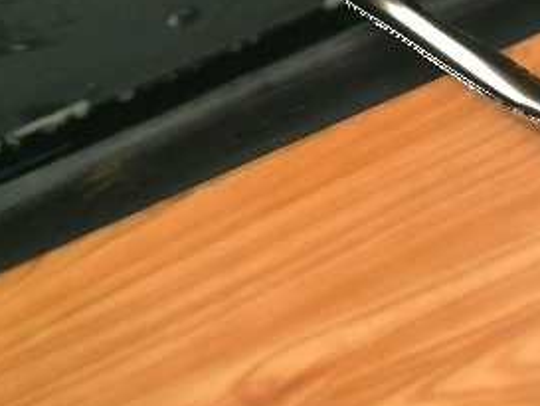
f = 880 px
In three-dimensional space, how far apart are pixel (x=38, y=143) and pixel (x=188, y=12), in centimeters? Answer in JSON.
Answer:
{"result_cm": 5.2}
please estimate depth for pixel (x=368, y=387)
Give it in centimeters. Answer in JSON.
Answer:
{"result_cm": 15.8}
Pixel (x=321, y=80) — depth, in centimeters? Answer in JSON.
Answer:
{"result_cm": 22.9}
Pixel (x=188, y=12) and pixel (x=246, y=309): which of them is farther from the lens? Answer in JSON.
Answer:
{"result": "pixel (x=188, y=12)"}
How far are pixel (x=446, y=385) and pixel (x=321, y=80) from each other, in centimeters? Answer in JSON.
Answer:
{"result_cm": 10.1}
